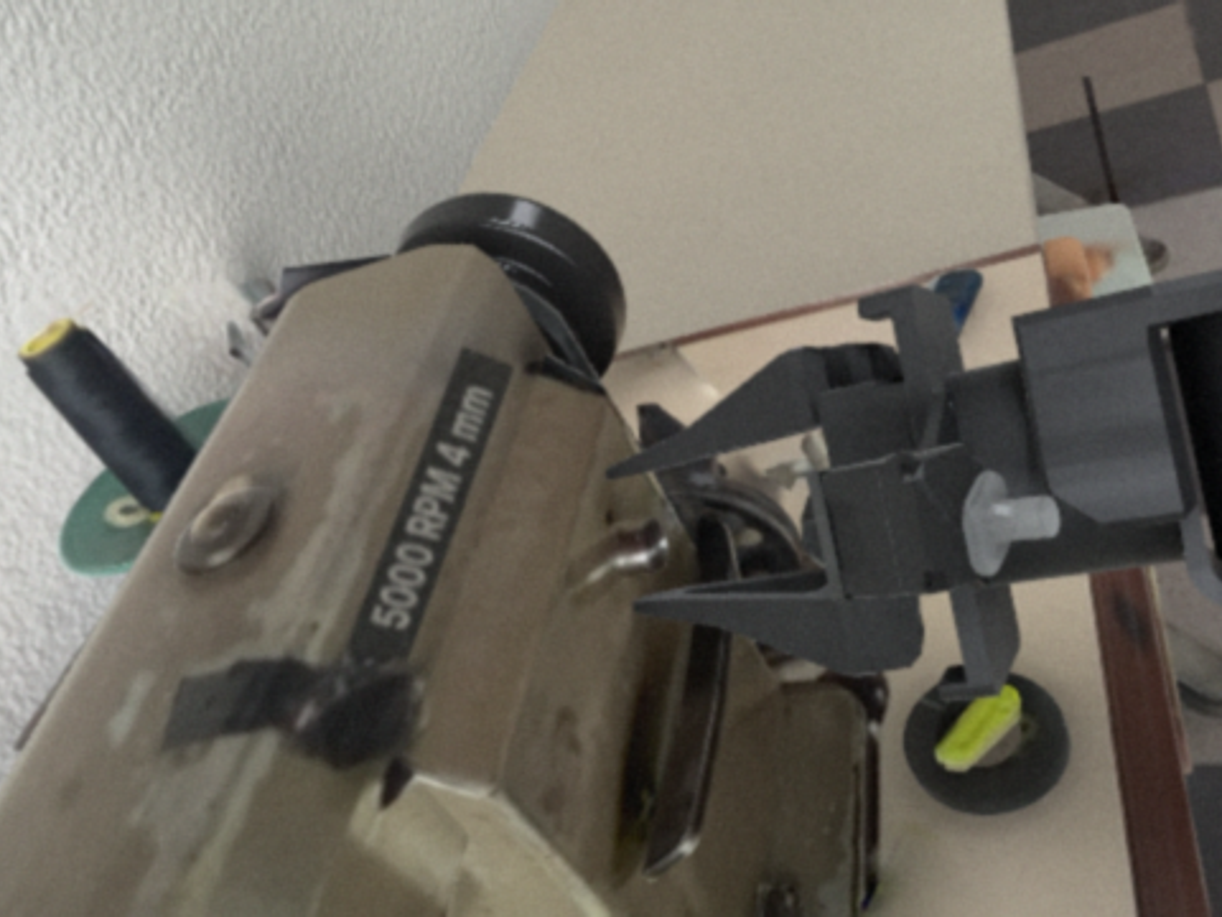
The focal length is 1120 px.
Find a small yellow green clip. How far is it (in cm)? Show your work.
Pixel: (966, 734)
Opposite edges: (939, 764), (1017, 690)
Span in pixels = sqrt((1017 - 939)^2 + (764 - 690)^2) = 108 px
Real span ≈ 3.8 cm
Depth = focal length * real span / span in pixels = 1120 * 3.8 / 108 = 39.4 cm
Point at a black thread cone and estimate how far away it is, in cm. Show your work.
Pixel: (54, 352)
Opposite edges: (81, 437), (142, 382)
Span in pixels = sqrt((142 - 81)^2 + (437 - 382)^2) = 82 px
Real span ≈ 4.1 cm
Depth = focal length * real span / span in pixels = 1120 * 4.1 / 82 = 56.0 cm
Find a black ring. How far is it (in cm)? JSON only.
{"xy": [935, 719], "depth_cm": 40.1}
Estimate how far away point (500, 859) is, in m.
0.282
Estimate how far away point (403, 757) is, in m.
0.256
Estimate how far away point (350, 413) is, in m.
0.289
